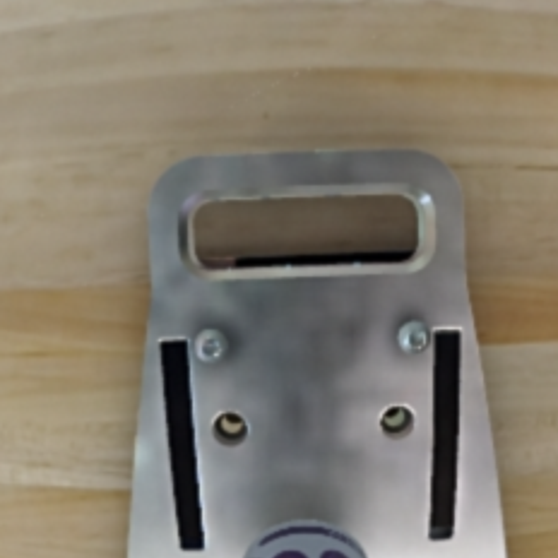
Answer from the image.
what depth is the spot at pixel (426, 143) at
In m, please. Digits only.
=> 0.280
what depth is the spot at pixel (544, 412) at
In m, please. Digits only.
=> 0.277
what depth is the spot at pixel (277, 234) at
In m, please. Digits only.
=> 0.281
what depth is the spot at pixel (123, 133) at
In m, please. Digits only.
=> 0.283
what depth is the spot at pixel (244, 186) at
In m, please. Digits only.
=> 0.238
